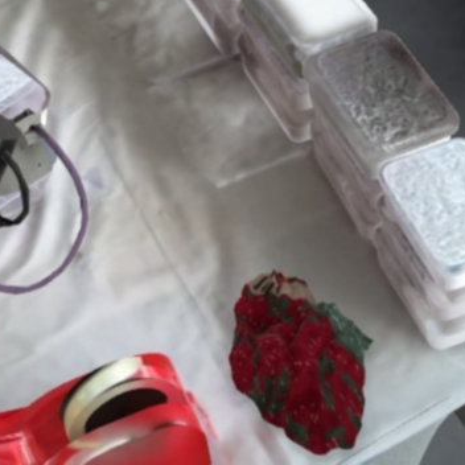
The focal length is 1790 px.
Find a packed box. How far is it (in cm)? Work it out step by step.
Position in the image: (361, 98)
Opposite edges: (333, 130), (421, 67)
Size in pixels = √((421 - 333)² + (130 - 67)²) = 108 px
Real size ≈ 9.8 cm
Distance = focal length × real size / size in pixels = 1790 × 9.8 / 108 = 162.4 cm
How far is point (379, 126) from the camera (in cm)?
158.7
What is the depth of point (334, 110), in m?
1.60
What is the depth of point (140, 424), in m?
1.48
